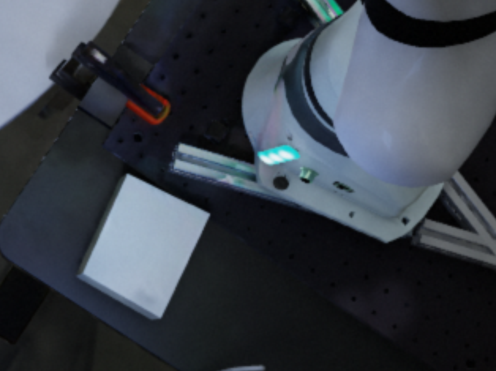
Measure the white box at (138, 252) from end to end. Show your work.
Real size ≈ 11.0 cm
Edges: (115, 299), (167, 193)
Size in pixels = √((167 - 115)² + (299 - 193)²) = 118 px
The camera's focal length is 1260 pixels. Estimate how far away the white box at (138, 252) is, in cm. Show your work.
Distance from the camera = focal length · real size / size in pixels = 1260 · 11.0 / 118 = 117.5 cm
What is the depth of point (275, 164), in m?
1.209
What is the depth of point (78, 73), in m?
1.256
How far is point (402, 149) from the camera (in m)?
0.856
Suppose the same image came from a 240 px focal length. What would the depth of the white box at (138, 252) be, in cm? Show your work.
Distance from the camera = focal length · real size / size in pixels = 240 · 11.0 / 118 = 22.4 cm
